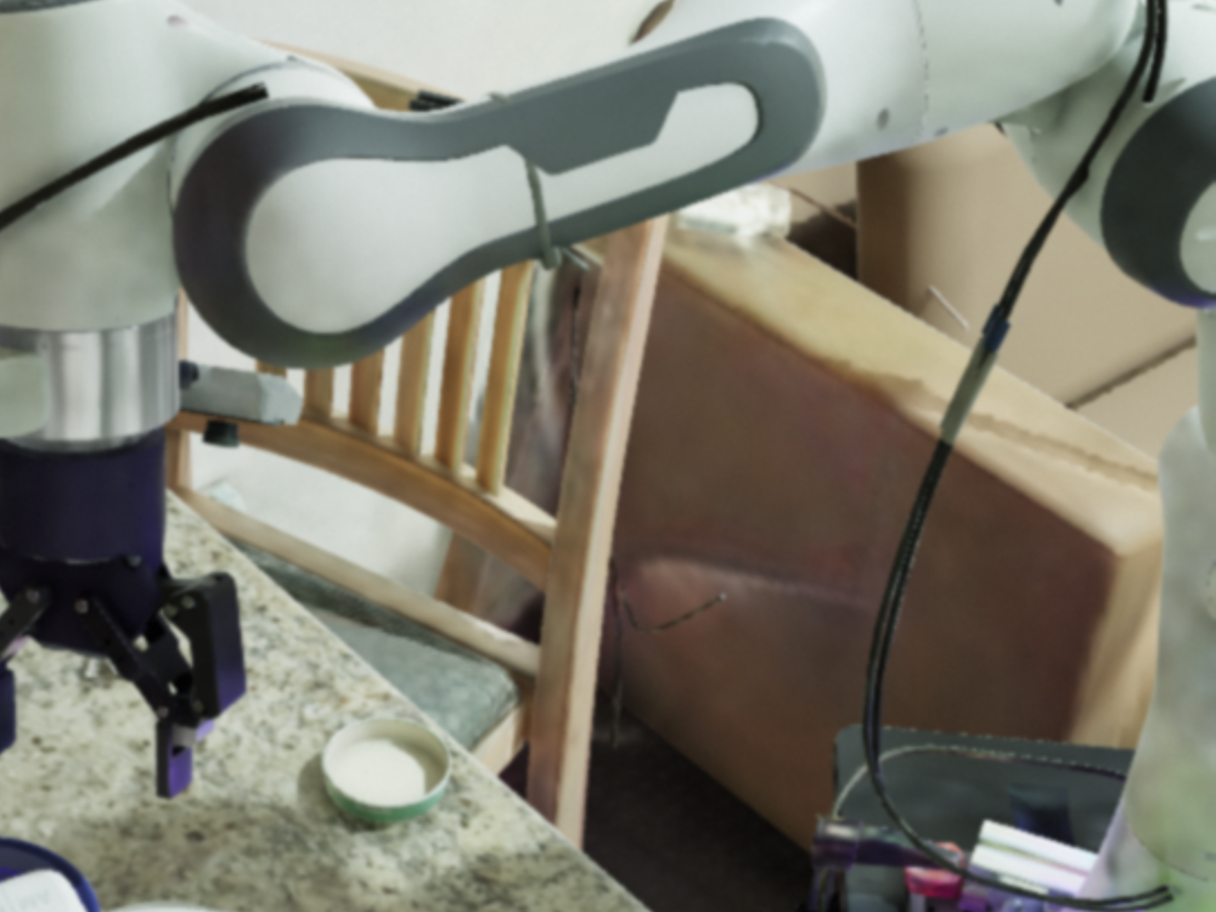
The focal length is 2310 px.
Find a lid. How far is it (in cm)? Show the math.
Position in the image: (394, 779)
Endpoints: (321, 770), (450, 770)
Size in the image = 450 - 321 = 129 px
Physical size ~ 7.5 cm
Distance from the camera = focal length * physical size / size in the image = 2310 * 7.5 / 129 = 134.3 cm
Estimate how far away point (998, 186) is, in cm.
227.9
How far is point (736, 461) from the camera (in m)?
2.343
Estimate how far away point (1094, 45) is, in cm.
95.7
